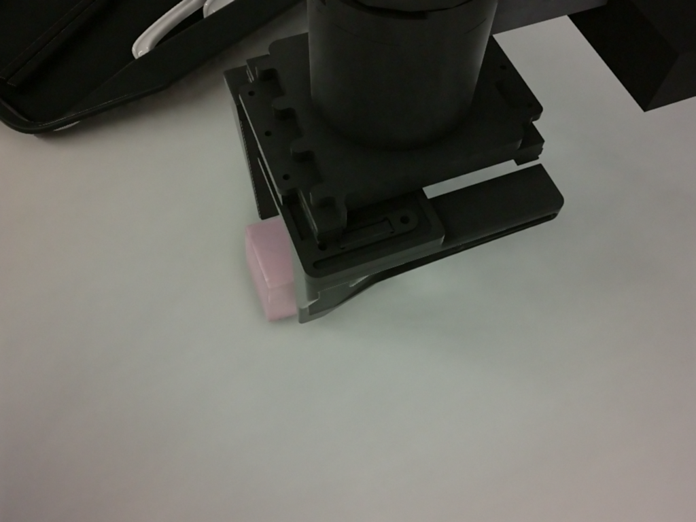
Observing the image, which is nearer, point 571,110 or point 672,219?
point 672,219

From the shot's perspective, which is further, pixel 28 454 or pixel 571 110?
pixel 571 110

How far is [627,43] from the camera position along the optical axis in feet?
0.69

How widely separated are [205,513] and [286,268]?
0.347 feet

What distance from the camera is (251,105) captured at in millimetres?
227

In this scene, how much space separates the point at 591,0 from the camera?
0.686ft

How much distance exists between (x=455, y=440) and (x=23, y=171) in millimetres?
257

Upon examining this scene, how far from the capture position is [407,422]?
285 millimetres

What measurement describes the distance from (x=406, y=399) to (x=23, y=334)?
0.18 metres

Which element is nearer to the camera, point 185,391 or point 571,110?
point 185,391

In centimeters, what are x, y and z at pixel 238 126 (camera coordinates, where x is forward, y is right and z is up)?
(26.7, -4.6, 5.7)

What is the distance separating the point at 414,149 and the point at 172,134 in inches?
7.58

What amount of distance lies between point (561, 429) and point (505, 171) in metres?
0.15

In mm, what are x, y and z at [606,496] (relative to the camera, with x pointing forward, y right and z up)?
(278, 113, -103)

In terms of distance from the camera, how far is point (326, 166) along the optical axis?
0.21 meters

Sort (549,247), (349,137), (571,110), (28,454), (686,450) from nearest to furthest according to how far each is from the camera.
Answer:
(349,137)
(28,454)
(686,450)
(549,247)
(571,110)

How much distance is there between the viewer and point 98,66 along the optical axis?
0.37 metres

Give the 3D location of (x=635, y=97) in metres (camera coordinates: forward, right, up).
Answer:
(0.214, 0.097, 0.055)

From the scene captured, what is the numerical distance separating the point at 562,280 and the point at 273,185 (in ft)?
0.59

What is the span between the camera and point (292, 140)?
0.22 metres

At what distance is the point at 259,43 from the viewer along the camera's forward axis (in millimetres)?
404

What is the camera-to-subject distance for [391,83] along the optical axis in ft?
0.60

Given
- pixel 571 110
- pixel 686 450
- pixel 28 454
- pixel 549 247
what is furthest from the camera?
pixel 571 110
